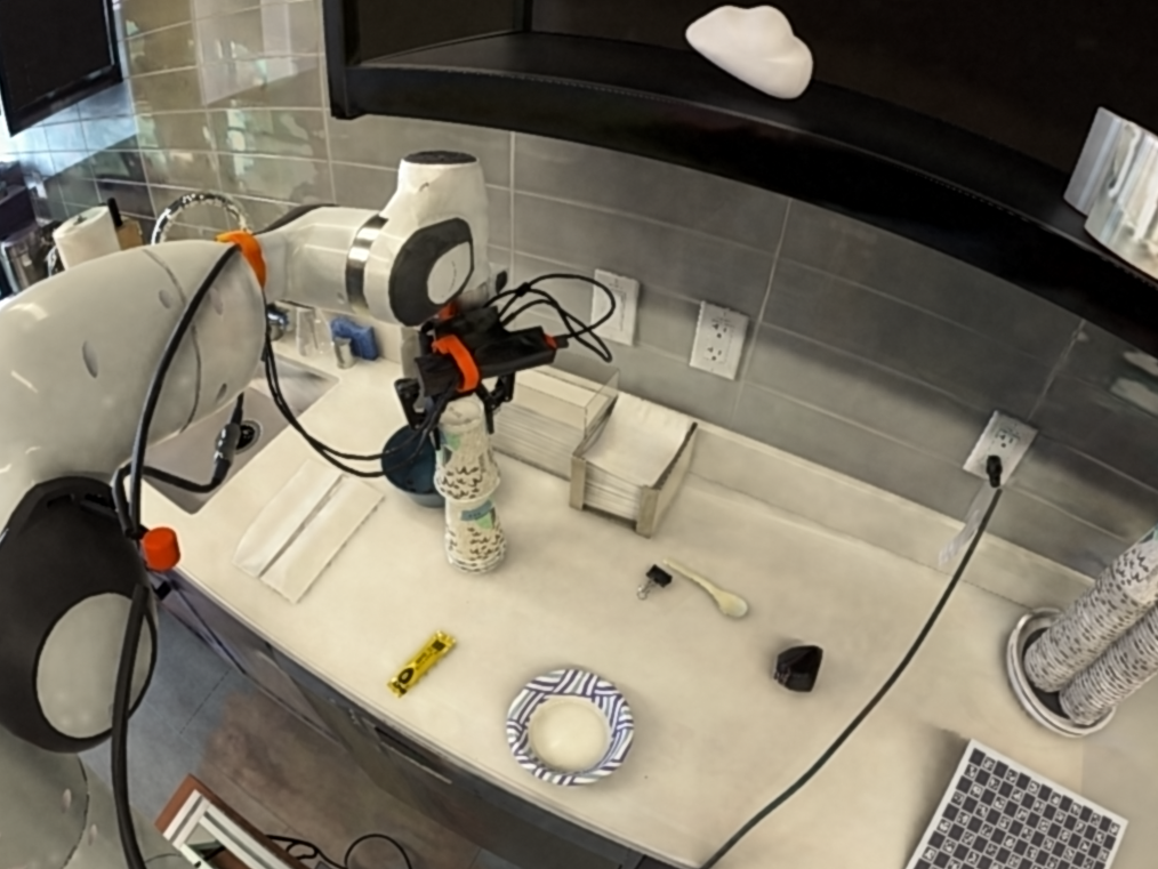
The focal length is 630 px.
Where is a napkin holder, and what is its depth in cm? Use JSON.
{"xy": [645, 519], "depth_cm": 93.6}
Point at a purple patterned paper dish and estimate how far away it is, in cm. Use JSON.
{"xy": [549, 727], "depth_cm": 74.4}
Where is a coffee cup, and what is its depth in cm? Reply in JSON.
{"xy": [458, 480], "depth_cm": 75.4}
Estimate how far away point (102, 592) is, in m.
0.19
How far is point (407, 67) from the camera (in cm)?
43.1
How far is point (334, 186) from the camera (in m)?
0.96
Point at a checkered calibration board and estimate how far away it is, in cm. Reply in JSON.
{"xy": [1000, 823], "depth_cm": 65.4}
